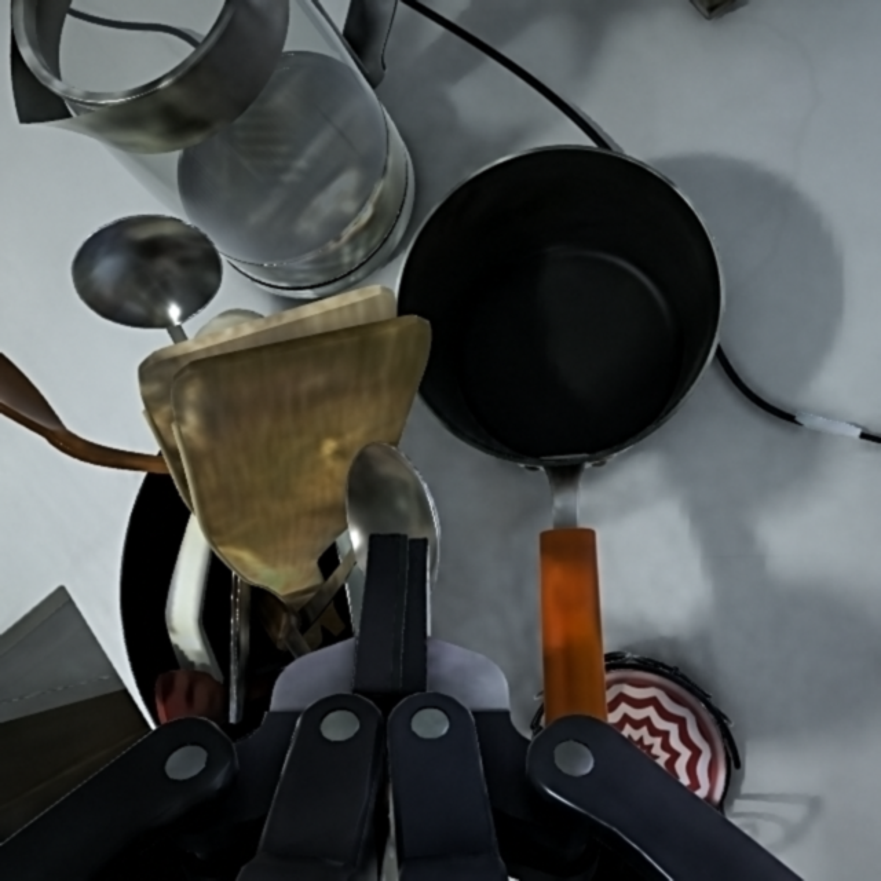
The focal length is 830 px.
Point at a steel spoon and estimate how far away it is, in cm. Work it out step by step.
Location: (179, 276)
Endpoints: (78, 247), (215, 294)
Size in the image = √((215 - 78)² + (294 - 247)²) = 145 px
Real size ≈ 6.6 cm
Depth = focal length × real size / size in the image = 830 × 6.6 / 145 = 37.8 cm
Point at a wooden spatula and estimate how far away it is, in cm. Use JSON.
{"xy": [260, 453], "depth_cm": 31.6}
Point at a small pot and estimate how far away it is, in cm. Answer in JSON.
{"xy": [521, 304], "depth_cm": 55.0}
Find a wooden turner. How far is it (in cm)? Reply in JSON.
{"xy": [212, 344], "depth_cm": 27.6}
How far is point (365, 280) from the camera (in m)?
0.582
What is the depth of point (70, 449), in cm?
40.2
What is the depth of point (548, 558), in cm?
39.9
